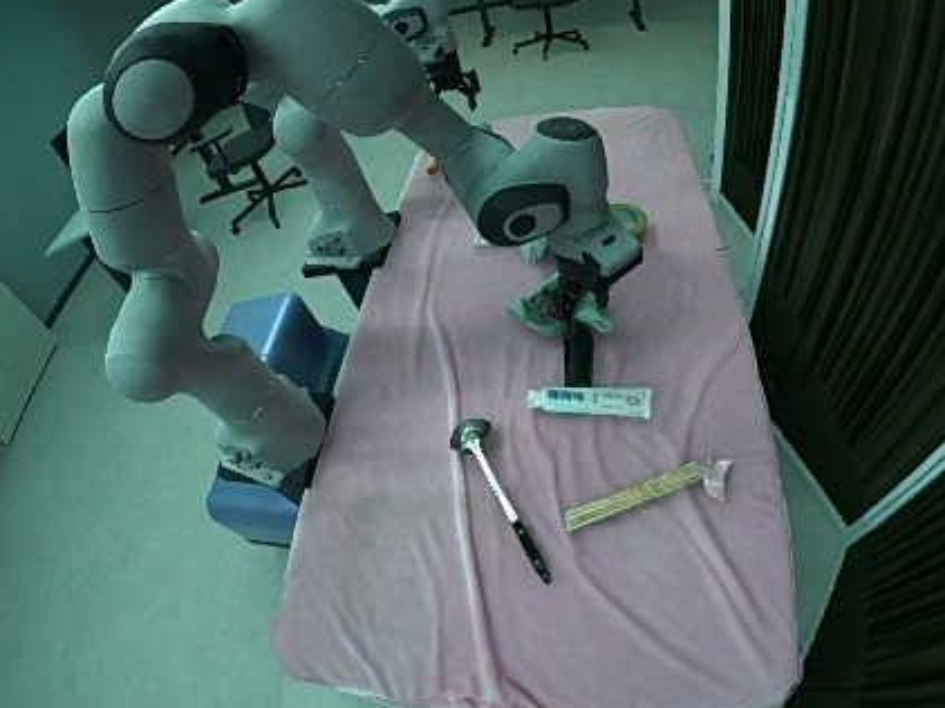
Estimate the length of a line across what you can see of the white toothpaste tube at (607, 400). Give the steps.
True size ≈ 16.3 cm
Endpoints: (542, 396), (651, 404)
Size in pixels = √((651 - 542)² + (404 - 396)²) = 109 px
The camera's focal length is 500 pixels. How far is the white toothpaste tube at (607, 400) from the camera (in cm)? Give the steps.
Depth = focal length · true size / size in pixels = 500 · 16.3 / 109 = 74.8 cm
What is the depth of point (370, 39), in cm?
33.0
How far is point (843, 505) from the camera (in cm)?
115.8
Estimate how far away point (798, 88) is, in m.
0.728
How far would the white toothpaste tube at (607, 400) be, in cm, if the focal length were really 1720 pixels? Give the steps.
Depth = focal length · true size / size in pixels = 1720 · 16.3 / 109 = 257.2 cm
